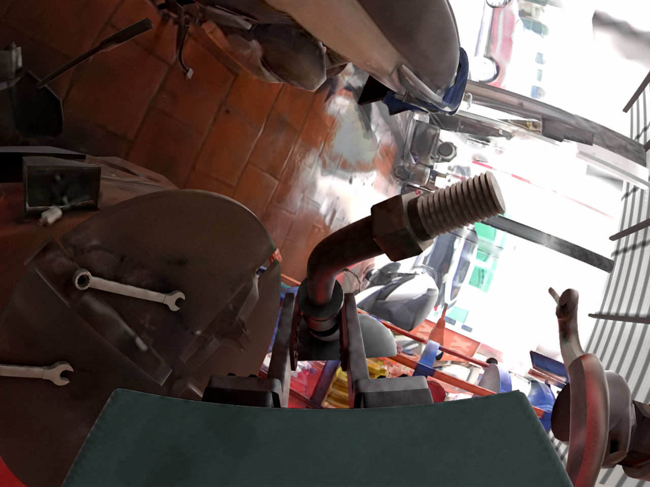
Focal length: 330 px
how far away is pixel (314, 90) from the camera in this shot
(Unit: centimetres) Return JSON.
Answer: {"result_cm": 95.1}
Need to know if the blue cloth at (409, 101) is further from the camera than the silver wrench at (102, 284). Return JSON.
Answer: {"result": true}
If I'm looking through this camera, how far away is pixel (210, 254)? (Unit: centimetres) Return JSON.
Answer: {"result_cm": 41.8}
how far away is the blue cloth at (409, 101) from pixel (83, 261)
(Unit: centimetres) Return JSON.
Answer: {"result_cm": 83.6}
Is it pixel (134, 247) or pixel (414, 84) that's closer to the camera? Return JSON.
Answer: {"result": "pixel (134, 247)"}
